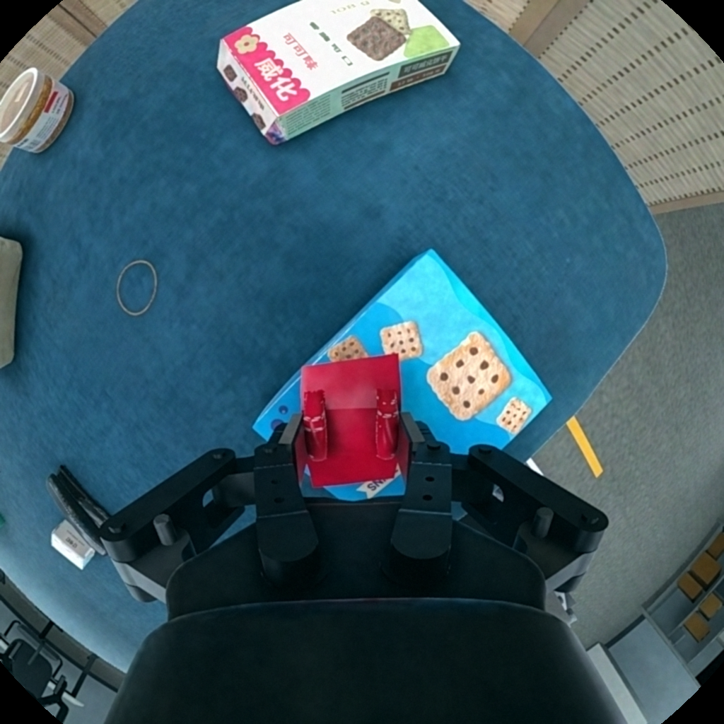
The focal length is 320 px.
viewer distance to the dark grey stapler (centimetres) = 23.1
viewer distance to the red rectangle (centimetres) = 15.5
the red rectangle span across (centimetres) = 4.2
